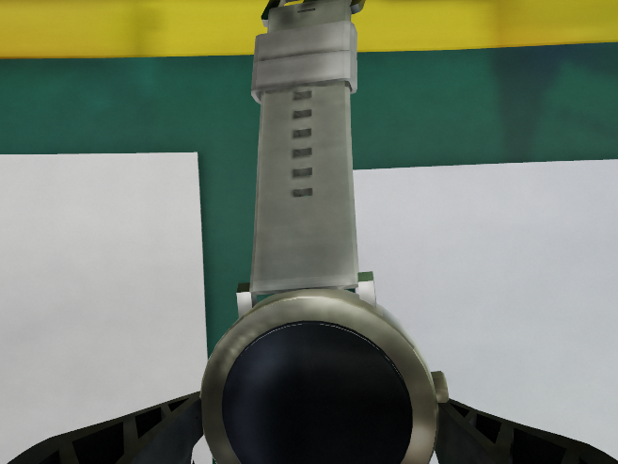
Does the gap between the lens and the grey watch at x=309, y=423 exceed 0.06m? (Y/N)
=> Y
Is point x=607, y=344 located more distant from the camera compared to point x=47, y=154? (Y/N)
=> Y
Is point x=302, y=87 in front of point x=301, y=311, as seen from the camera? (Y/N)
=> N
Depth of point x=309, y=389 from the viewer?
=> around 0.103m
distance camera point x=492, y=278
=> around 0.256m
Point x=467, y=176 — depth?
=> around 0.252m
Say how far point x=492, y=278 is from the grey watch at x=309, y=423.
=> around 0.176m
